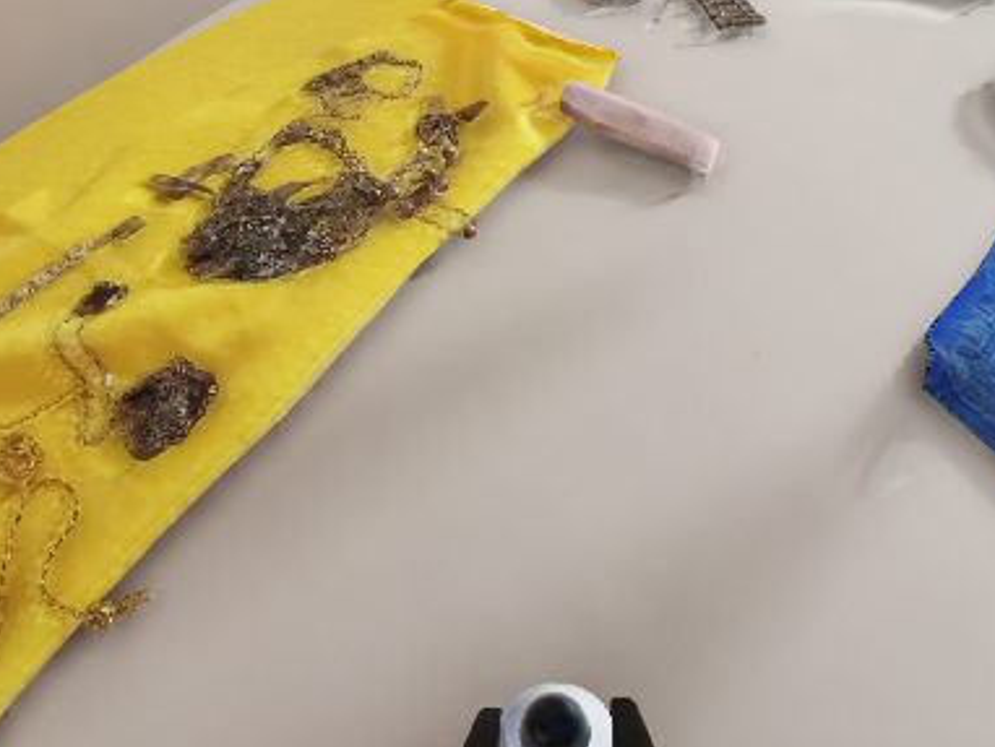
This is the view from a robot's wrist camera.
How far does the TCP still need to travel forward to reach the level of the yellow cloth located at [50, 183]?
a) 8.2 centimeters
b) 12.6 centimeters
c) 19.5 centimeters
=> c
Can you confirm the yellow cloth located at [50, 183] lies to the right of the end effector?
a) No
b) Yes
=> a
